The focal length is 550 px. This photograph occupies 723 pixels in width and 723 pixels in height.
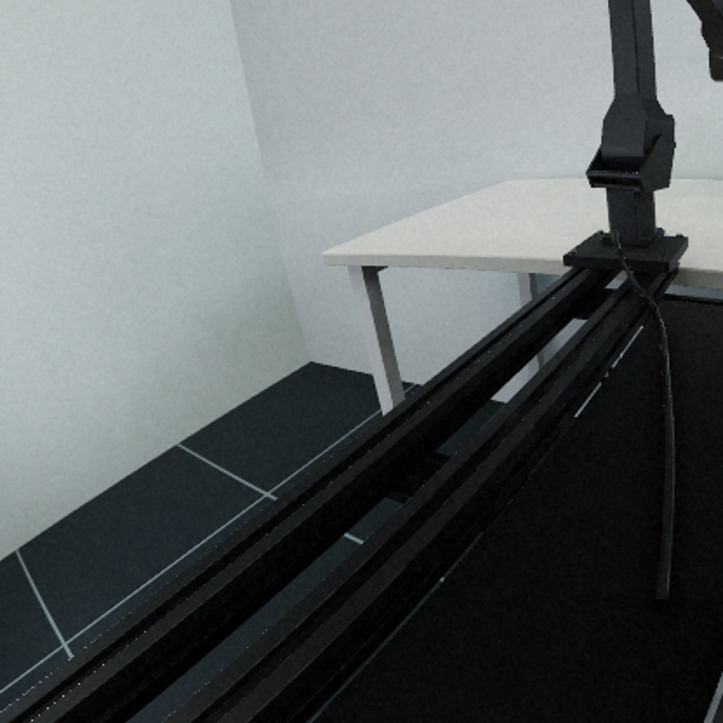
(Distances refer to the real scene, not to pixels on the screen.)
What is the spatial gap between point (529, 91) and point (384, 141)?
1.807ft

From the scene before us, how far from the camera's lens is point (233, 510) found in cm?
162.2

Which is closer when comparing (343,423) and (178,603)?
(178,603)

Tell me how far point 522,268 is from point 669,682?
0.63 metres

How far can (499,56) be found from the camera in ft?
4.28

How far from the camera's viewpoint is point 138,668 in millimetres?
221

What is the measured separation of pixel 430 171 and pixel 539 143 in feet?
1.28

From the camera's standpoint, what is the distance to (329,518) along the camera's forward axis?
313 mm

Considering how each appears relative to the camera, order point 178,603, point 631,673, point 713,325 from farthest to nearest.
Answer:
1. point 713,325
2. point 178,603
3. point 631,673

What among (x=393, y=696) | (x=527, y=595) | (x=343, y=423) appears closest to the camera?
(x=393, y=696)

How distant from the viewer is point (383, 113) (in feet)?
5.46

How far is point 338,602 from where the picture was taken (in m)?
0.24

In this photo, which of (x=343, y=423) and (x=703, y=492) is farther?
(x=343, y=423)

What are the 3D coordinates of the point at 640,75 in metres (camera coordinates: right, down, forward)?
(0.294, -0.316, 0.487)

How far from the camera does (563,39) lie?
3.806 feet

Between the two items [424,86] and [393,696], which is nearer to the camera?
[393,696]

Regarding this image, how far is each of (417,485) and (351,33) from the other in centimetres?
170.7

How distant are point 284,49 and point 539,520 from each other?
6.696ft

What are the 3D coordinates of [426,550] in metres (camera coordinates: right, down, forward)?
(0.030, 0.091, 0.253)

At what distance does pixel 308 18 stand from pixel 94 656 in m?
2.00

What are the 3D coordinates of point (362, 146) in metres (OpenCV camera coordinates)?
(-0.009, -0.732, 1.784)

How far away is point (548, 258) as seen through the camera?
0.70 meters

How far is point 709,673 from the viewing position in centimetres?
16.4
